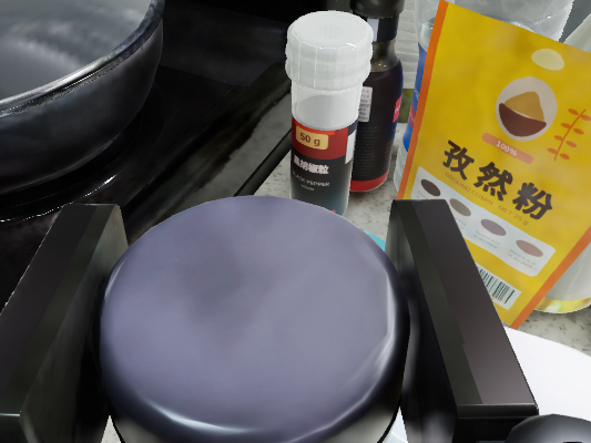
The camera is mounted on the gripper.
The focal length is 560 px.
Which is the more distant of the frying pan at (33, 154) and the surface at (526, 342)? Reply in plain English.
Of the frying pan at (33, 154) and the surface at (526, 342), the more distant from the viewpoint is the frying pan at (33, 154).
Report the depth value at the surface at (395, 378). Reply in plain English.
The range from the camera to the surface at (395, 378) is 6.3 cm.
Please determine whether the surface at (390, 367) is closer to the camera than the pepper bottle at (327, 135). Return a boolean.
true
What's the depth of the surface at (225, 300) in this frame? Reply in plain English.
The distance between the lens and the surface at (225, 300) is 6.8 cm.
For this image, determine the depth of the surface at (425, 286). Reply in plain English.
The distance from the camera to the surface at (425, 286) is 6.3 cm.
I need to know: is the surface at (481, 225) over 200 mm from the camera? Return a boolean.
true
